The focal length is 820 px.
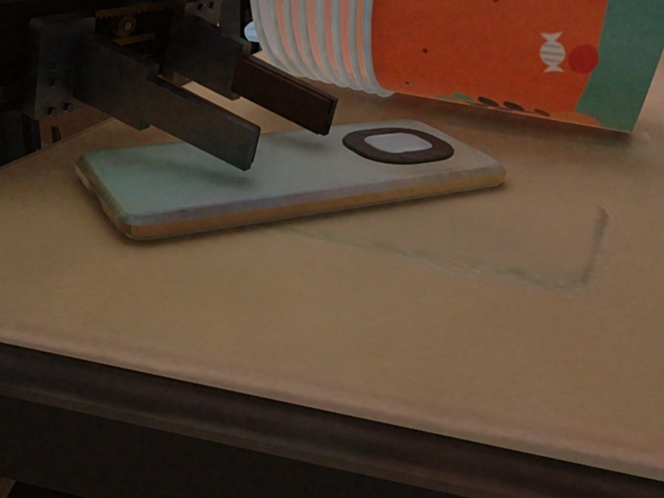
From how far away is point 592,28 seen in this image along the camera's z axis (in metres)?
0.359

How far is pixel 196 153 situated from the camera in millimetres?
326

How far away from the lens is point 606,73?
37.0 cm

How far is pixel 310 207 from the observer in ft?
0.962

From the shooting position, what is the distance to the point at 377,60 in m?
0.409

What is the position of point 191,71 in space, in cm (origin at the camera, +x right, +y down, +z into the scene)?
(-6.2, -7.9, 36.5)

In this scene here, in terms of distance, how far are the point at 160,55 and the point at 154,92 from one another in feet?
0.250

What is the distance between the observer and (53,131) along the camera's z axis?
3.223 feet

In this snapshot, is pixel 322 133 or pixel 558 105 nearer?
pixel 322 133

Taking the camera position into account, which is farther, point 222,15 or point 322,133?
point 222,15

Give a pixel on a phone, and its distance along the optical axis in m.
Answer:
[215, 188], 0.292 m

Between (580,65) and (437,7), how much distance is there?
0.070m

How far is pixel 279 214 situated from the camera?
0.288 m

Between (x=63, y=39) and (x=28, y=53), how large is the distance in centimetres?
1.3

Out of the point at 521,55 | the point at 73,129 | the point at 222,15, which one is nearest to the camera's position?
the point at 521,55

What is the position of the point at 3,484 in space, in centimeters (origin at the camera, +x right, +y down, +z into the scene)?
(-17.9, 12.8, 45.2)

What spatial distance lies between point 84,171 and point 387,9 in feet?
0.534

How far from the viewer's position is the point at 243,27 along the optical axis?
97.7 centimetres
